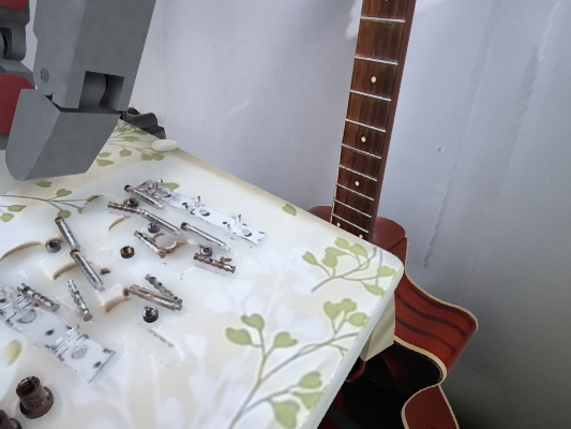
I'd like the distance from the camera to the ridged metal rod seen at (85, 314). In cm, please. 17.1 centimeters from the camera.
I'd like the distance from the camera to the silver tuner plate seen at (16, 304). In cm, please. 17.0 centimeters from the camera.
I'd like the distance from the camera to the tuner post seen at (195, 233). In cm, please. 22.6 centimeters from the camera.
